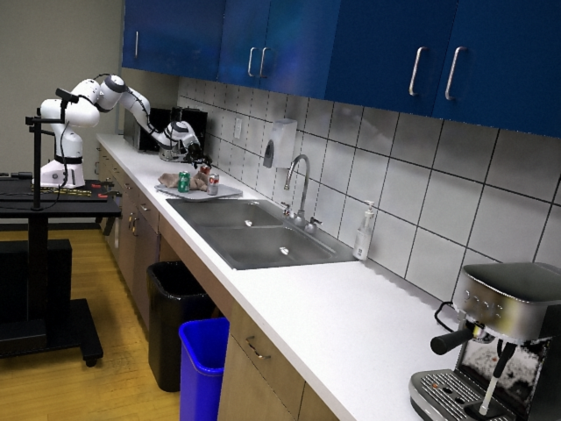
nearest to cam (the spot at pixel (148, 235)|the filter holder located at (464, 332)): filter holder located at (464, 332)
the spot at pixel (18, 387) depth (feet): 6.5
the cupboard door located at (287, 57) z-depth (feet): 5.1
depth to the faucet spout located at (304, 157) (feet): 6.1
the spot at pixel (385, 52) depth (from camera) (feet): 3.7
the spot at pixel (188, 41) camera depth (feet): 6.6
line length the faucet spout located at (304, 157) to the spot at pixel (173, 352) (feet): 3.5
